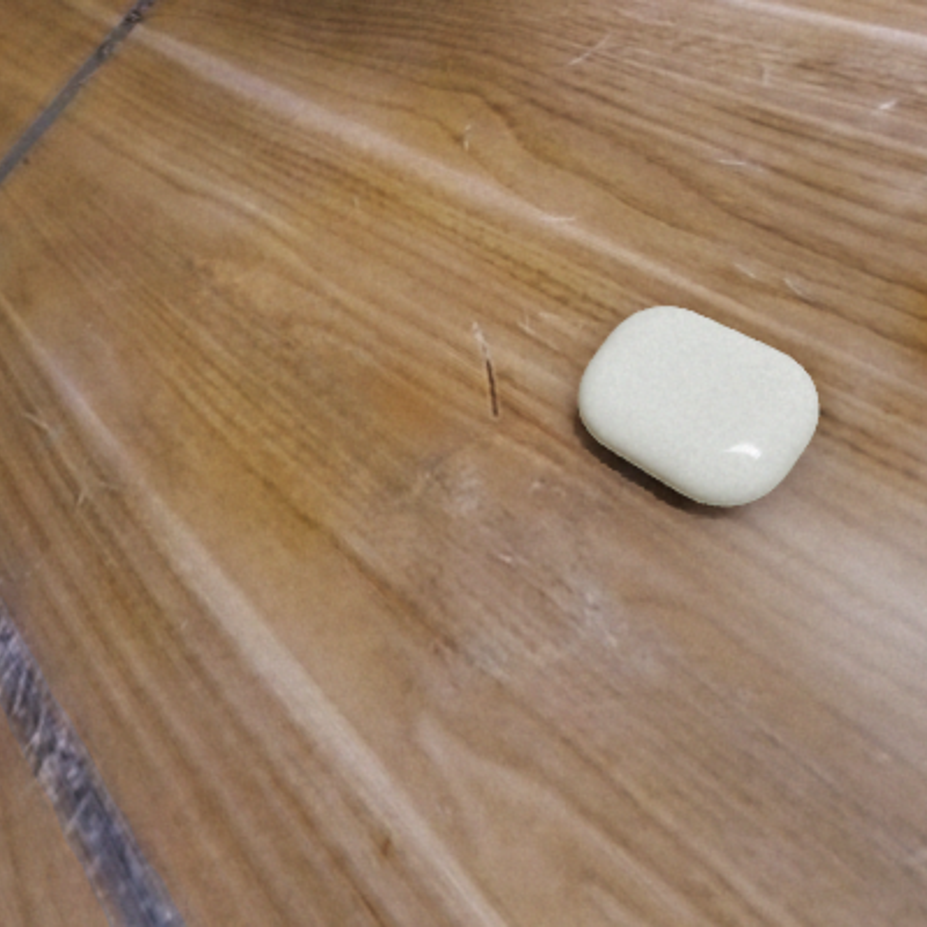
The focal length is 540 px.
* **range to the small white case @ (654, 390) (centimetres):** 14.2
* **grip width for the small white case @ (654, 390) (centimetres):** 5.8
